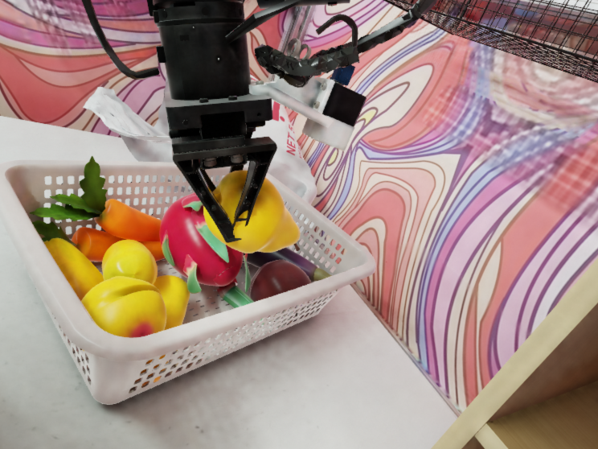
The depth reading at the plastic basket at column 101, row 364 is 0.271 m.
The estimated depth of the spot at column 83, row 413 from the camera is 0.303 m.
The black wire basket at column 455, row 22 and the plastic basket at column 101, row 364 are 0.418 m apart.
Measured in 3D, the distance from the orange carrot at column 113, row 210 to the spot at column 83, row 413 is 0.202 m.
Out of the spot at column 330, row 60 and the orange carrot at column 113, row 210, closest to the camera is the spot at column 330, row 60.
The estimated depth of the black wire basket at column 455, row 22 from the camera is 0.370 m.
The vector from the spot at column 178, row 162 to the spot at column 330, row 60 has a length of 0.113 m.
